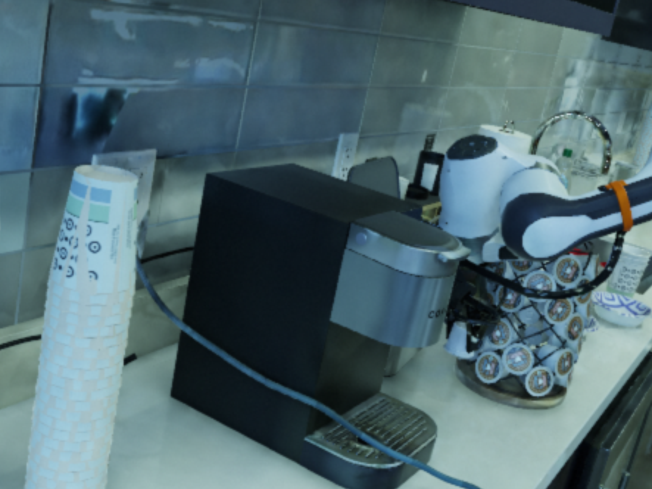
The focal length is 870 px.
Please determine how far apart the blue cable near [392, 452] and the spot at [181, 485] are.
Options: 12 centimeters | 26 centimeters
26 centimeters
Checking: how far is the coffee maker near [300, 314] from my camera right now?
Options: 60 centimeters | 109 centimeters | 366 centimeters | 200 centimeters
109 centimeters
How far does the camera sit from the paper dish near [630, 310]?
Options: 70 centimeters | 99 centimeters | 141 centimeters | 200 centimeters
200 centimeters
